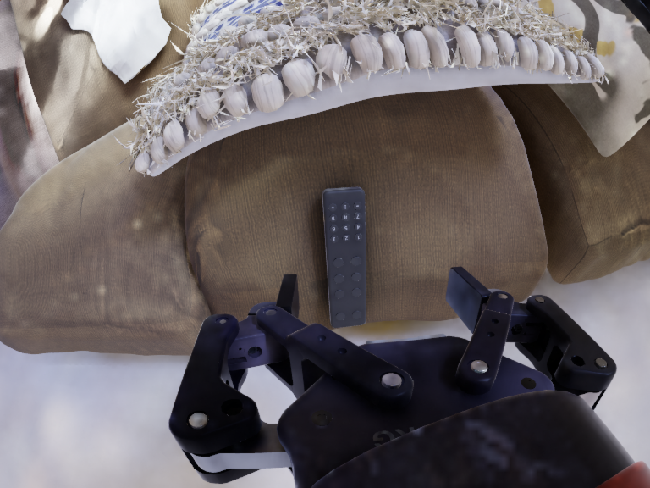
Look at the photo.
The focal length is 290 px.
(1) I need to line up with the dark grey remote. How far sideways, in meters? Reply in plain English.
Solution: The horizontal offset in the image from the tool tip to the dark grey remote is 0.007 m to the left.
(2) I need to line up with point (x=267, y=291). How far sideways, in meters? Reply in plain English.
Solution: The horizontal offset in the image from the tool tip to point (x=267, y=291) is 0.094 m to the left.
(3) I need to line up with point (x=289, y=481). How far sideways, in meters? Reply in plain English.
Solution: The horizontal offset in the image from the tool tip to point (x=289, y=481) is 0.079 m to the left.
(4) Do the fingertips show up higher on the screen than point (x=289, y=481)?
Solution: Yes.
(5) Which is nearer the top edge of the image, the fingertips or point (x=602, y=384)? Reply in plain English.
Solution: The fingertips are nearer the top of the image than point (x=602, y=384).
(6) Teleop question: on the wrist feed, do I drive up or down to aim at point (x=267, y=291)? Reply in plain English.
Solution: To point straight at point (x=267, y=291), the robot's hand shifts in its camera picture down.
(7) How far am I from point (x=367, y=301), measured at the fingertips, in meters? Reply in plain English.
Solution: Straight-line range from the fingertips to point (x=367, y=301): 0.217 m.
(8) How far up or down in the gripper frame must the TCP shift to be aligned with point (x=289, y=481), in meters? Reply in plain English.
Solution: Viewed through the wrist-mounted camera, point (x=289, y=481) is displaced vertically from the gripper's boresight by 0.375 m down.
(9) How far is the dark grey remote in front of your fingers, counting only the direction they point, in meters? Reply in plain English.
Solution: The gripper's remaining advance to be level with the dark grey remote is 0.144 m.
